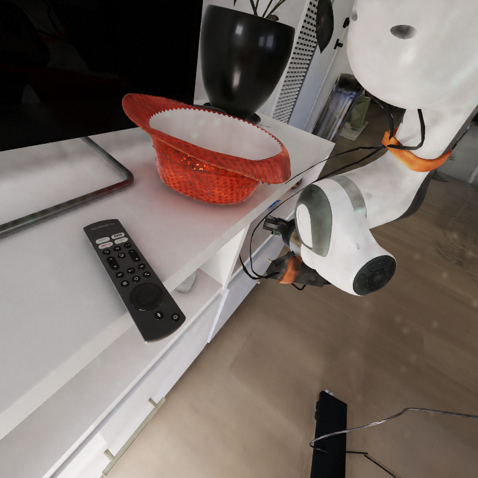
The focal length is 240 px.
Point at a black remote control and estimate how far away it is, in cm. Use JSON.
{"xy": [109, 248], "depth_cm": 25.0}
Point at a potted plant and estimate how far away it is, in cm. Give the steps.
Position in the image: (257, 56)
Endpoints: (200, 60), (288, 60)
Size in the image = 288 - 200 = 88 px
Physical size ≈ 21.6 cm
Depth = focal length × physical size / size in the image = 240 × 21.6 / 88 = 58.9 cm
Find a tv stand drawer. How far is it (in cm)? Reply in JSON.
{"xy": [240, 288], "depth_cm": 66.4}
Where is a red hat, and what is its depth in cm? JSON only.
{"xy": [227, 145], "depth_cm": 43.4}
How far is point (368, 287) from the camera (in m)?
0.34
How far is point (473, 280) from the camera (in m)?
1.42
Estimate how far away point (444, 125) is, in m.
0.25
